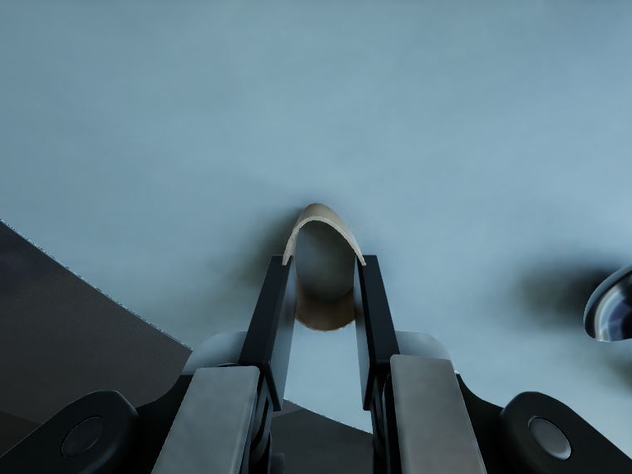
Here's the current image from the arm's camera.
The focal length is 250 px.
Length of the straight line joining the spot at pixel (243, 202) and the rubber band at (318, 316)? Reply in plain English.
About 5.1cm, straight-line.
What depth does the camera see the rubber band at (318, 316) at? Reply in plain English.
9.8cm, roughly.
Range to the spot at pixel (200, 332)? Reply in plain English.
I'd estimate 11.9cm.
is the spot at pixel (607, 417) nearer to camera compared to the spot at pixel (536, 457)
no
